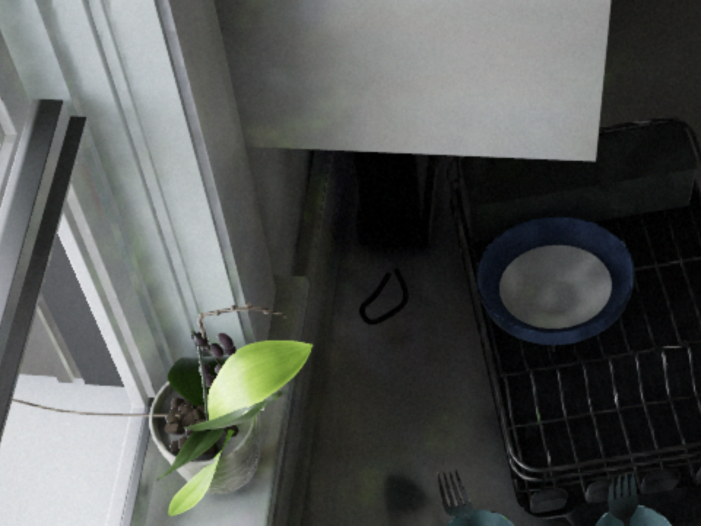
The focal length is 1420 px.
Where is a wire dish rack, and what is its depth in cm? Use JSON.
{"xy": [647, 167], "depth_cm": 166.9}
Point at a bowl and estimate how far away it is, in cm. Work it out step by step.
Position in the image: (565, 272)
Endpoints: (499, 287), (611, 287)
Size in pixels = 611 − 499 = 112 px
Actual size ≈ 12.9 cm
Distance = focal length × actual size ÷ size in pixels = 1420 × 12.9 ÷ 112 = 163.6 cm
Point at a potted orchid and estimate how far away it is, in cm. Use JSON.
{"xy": [186, 415], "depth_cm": 128.3}
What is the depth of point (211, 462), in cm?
125.3
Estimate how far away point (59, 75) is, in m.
1.00
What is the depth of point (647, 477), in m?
1.47
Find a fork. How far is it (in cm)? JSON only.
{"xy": [625, 507], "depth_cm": 145.6}
